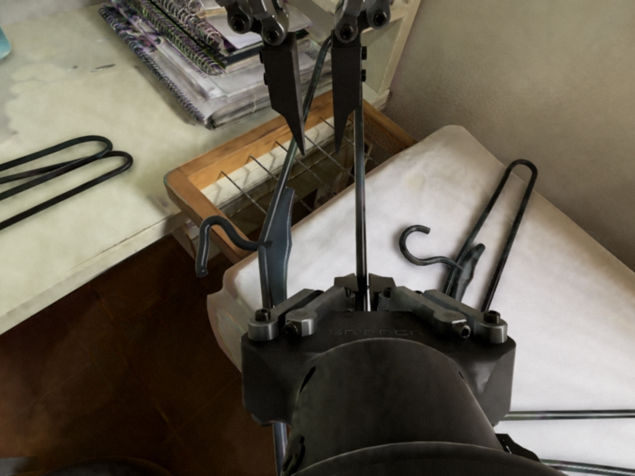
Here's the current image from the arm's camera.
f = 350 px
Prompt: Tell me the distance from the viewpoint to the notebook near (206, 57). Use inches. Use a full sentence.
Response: Seen from the camera, the notebook near (206, 57) lies at a depth of 19 in.

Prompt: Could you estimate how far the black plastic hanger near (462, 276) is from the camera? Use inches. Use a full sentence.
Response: Seen from the camera, the black plastic hanger near (462, 276) lies at a depth of 13 in.

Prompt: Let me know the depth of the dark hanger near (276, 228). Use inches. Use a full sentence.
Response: The estimated depth of the dark hanger near (276, 228) from the camera is 10 in.

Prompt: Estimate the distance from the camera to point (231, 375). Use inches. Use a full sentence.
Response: Point (231, 375) is at a depth of 39 in.

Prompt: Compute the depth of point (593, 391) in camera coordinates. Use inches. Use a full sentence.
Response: The scene depth at point (593, 391) is 12 in.

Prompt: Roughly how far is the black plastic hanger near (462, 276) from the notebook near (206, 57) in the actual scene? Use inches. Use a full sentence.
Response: The black plastic hanger near (462, 276) and the notebook near (206, 57) sit about 17 in from each other.

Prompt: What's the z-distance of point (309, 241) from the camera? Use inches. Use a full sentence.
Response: From where the picture was taken, point (309, 241) is about 13 in away.

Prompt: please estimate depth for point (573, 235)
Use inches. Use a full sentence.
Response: From where the picture was taken, point (573, 235) is about 16 in away.

